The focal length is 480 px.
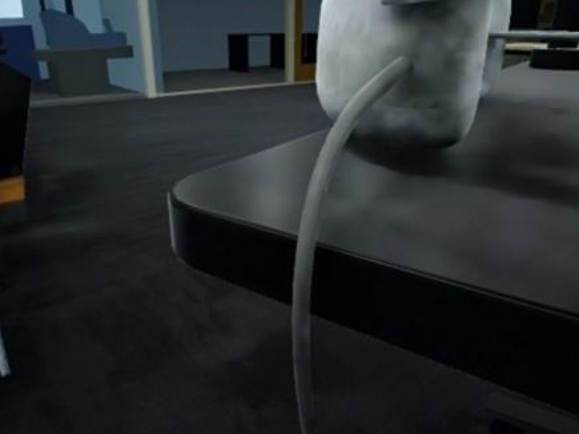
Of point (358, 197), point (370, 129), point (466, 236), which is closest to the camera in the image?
point (466, 236)

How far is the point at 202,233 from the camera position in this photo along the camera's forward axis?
124mm

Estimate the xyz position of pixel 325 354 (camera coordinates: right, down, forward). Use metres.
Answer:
(0.104, 0.402, 1.402)

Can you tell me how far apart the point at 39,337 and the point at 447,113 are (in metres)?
1.602

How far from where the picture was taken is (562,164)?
6.40 inches

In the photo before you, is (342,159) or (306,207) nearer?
(306,207)

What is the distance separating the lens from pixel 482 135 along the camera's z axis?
8.08 inches

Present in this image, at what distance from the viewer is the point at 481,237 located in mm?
107

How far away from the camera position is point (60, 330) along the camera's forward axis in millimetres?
1489

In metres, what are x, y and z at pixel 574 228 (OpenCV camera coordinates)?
(0.066, 0.003, 0.112)

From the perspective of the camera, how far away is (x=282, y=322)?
5.076 feet

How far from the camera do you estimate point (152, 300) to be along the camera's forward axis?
166.1 cm

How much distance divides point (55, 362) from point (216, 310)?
1.655ft

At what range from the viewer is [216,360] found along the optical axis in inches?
54.02

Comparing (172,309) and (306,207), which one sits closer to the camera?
(306,207)

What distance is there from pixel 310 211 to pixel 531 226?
0.179 feet

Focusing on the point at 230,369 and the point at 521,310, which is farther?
the point at 230,369

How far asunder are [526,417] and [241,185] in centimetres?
114.6

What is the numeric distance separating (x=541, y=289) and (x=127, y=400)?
130.9 cm

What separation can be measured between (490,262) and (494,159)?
85mm

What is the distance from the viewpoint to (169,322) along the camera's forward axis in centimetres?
153.8

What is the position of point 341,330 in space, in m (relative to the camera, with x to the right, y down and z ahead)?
(0.163, 0.358, 1.512)

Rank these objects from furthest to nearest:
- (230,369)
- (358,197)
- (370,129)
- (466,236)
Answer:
(230,369) > (370,129) > (358,197) > (466,236)
